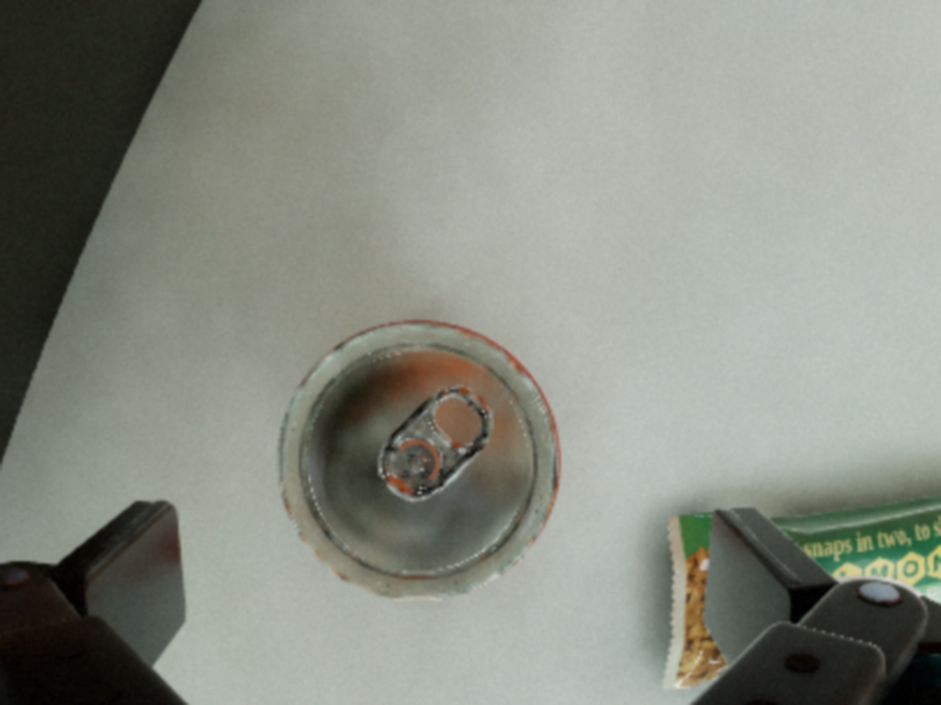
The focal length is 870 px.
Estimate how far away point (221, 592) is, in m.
0.254
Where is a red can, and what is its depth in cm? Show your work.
Pixel: (464, 455)
Endpoints: (278, 460), (560, 460)
Apparent size = 560 - 278 = 282 px
Actual size: about 5.3 cm
Distance from the camera = focal length * actual size / apparent size = 870 * 5.3 / 282 = 16.4 cm
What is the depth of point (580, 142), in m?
0.279
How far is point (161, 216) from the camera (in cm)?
27.4
